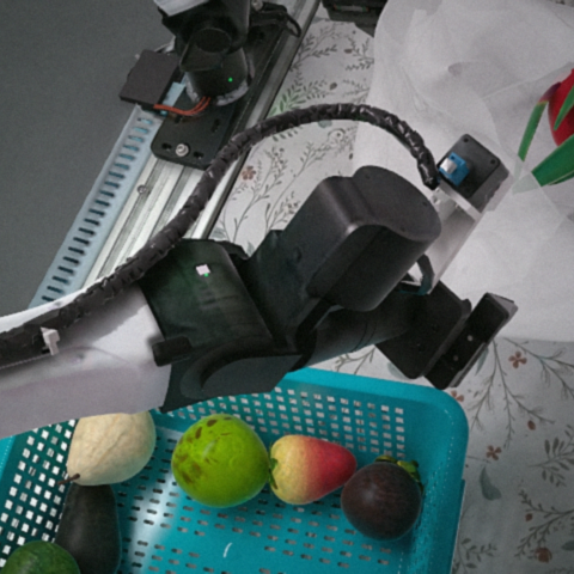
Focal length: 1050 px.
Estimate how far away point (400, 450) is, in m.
0.83
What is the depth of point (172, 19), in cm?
91.6
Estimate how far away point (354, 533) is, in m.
0.84
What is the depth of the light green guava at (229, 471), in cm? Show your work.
Actual span ≈ 7.4 cm
Opposite edges: (187, 429), (254, 496)
Span in the image = √((254 - 187)² + (496 - 429)²) = 95 px
Depth = focal length × actual span / span in the image = 1050 × 7.4 / 95 = 81.8 cm
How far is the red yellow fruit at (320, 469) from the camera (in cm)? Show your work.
Actual span ≈ 7.1 cm
Opposite edges: (269, 469), (356, 469)
Span in the image = 356 - 269 = 87 px
Depth = focal length × actual span / span in the image = 1050 × 7.1 / 87 = 85.7 cm
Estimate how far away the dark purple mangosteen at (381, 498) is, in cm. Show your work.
Actual span ≈ 6.7 cm
Opposite edges: (374, 540), (389, 455)
Span in the image = √((389 - 374)² + (540 - 455)²) = 86 px
Depth = focal length × actual span / span in the image = 1050 × 6.7 / 86 = 81.8 cm
